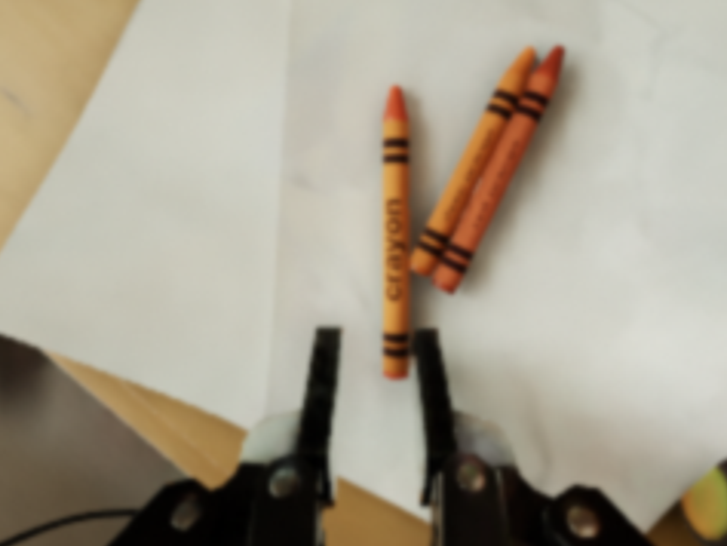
Query: Checking: how far is the spot at pixel [391, 449] from my camera right now?
Result: Maybe 15.9 centimetres.
Query: Estimate how far from the lens the red orange crayon near [492, 188] is.
Result: About 14.0 centimetres.
Query: The spot at pixel [535, 170] is how far from the camera?
Result: 14.6 centimetres.
Query: I want to know how far the spot at pixel [467, 56] is from the red orange crayon near [492, 188].
Result: 4.2 centimetres
Query: Compute the depth of the spot at pixel [452, 219] in camera coordinates.
Result: The camera is 14.2 centimetres from the spot at pixel [452, 219].
Query: Please report the distance between the lens and the spot at pixel [467, 56].
Result: The spot at pixel [467, 56] sits about 14.2 centimetres away.
Query: What depth does the camera see the spot at pixel [308, 210] at?
Result: Approximately 14.8 centimetres.
Query: Can you tell how far the spot at pixel [483, 191] is from the camera?
Result: I'd estimate 14.1 centimetres.
